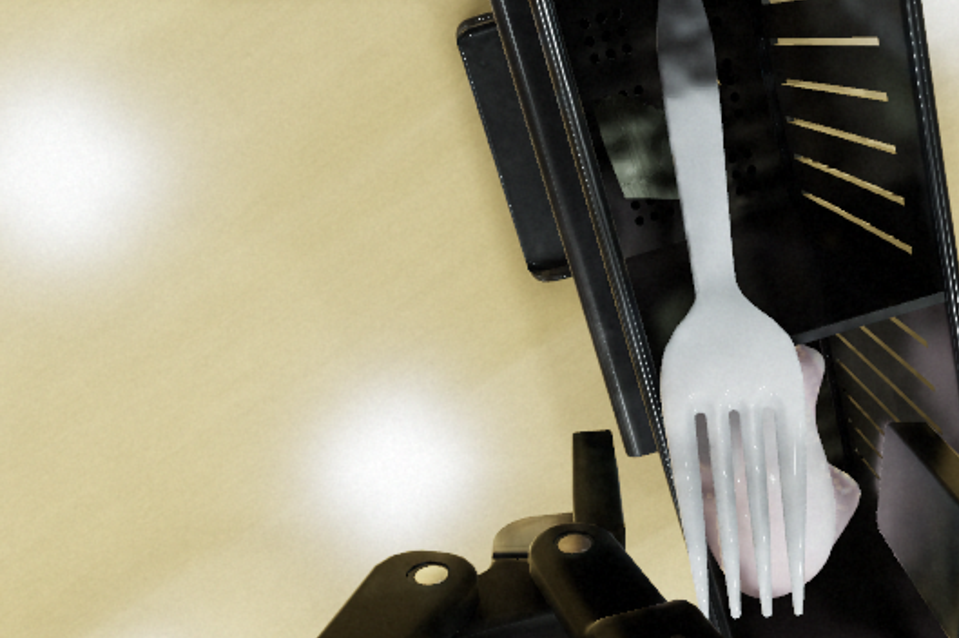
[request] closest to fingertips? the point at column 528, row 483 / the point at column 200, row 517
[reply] That would be the point at column 528, row 483.
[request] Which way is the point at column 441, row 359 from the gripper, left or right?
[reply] For the point at column 441, row 359, it's left.
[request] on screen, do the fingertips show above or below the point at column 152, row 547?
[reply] The fingertips appear above the point at column 152, row 547 in the photo.
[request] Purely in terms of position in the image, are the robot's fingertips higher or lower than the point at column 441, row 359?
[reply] The robot's fingertips are lower in the image.
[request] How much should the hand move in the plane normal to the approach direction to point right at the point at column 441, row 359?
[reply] It's 2.8 inches left and 0.8 inches down.
